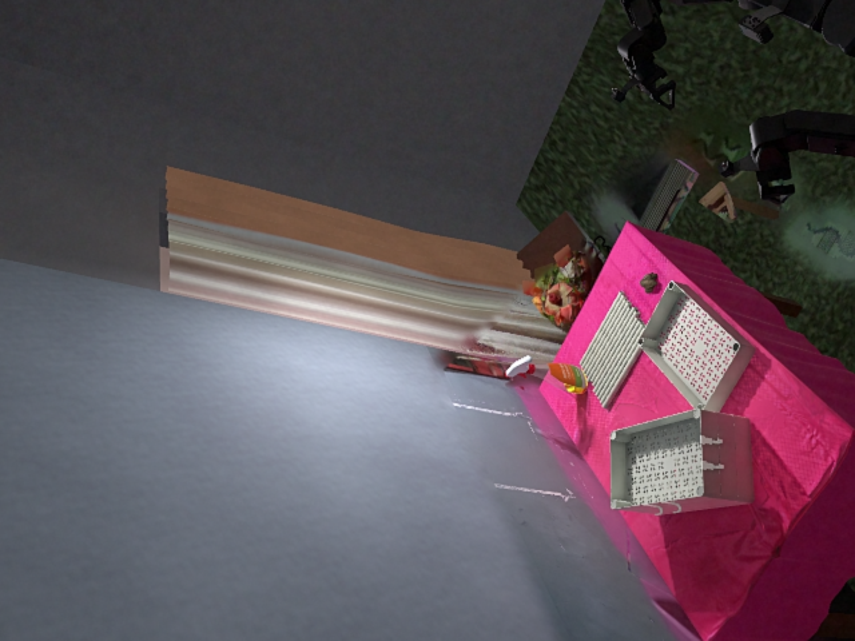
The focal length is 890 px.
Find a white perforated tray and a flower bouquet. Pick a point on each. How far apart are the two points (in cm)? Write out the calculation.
White perforated tray: pixel (649, 345), depth ≈ 256.5 cm
Flower bouquet: pixel (565, 307), depth ≈ 313.4 cm
Gap across the image ≈ 19.2 cm
Depth gap = 313.4 − 256.5 = 56.9 cm
Total distance = √(gap across the image² + depth gap²) = √(19.2² + 56.9²) = 60.1 cm
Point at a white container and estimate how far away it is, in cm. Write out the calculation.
Position in the image: (617, 458)
Edges: (663, 418), (668, 505)
Apparent size = √((668 − 663)² + (505 − 418)²) = 87 px
Actual size ≈ 22.7 cm
Distance from the camera = focal length × actual size / apparent size = 890 × 22.7 / 87 = 232.2 cm
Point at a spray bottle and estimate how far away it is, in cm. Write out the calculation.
Position in the image: (571, 381)
Edges: (511, 364), (587, 382)
Apparent size = √((587 − 511)² + (382 − 364)²) = 78 px
Actual size ≈ 25.9 cm
Distance from the camera = focal length × actual size / apparent size = 890 × 25.9 / 78 = 295.5 cm
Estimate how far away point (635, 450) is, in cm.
240.7
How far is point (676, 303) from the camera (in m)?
2.534
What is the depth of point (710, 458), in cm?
210.7
